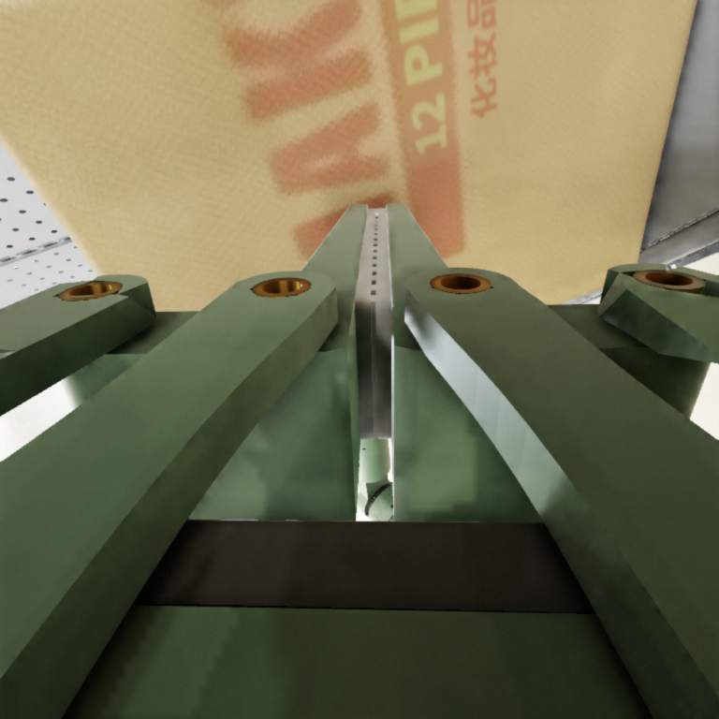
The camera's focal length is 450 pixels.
Range to the surface at (23, 145)? Answer: 3.6 in.
How far are the surface at (321, 56) and the surface at (189, 72) from each other? Answer: 1.1 in.
Which of the surface at (189, 72) and the surface at (201, 298) is the camera farther from? Answer: The surface at (201, 298).
Between the surface at (564, 171) and the surface at (173, 80), what's the distance? Answer: 4.2 in.
the depth at the surface at (234, 84)? Answer: 3.8 in.
